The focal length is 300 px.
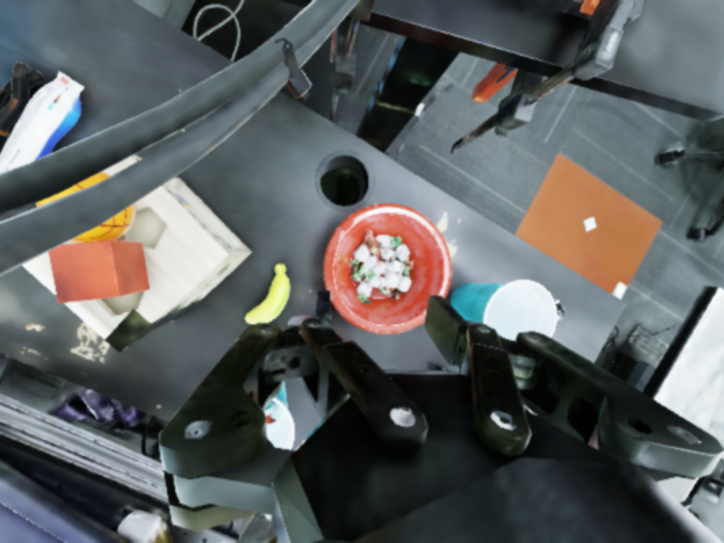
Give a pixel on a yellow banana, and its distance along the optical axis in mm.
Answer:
[254,316], 402 mm

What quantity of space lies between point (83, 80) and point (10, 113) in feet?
0.303

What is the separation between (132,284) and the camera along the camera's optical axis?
0.243 metres

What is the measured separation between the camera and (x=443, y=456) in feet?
0.233

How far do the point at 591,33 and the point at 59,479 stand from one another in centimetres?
69.0

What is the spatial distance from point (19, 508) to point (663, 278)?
2.108 meters

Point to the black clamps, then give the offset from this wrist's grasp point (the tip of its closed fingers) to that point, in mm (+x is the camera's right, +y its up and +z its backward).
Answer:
(711,483), offset (668, -396, -471)

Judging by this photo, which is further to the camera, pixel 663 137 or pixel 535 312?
pixel 663 137

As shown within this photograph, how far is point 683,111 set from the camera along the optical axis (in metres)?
0.335

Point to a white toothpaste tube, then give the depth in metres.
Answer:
(56,105), 0.335 metres

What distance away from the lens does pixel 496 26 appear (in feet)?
0.905

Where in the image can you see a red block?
(91, 281)

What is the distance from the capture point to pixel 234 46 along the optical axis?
1.058 m

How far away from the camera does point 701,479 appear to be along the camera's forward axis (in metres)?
0.088

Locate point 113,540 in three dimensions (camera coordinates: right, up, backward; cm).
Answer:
(-25.8, -27.8, -28.6)

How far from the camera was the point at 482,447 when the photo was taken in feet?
0.247

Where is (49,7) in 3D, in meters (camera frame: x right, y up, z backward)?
(-0.399, 0.336, -0.345)

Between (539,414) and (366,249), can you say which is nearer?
(539,414)

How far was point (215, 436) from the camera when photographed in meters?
0.065

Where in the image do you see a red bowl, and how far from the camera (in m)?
(419, 230), 0.428 m

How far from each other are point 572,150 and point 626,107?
0.310 meters

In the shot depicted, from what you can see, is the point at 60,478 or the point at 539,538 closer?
the point at 539,538
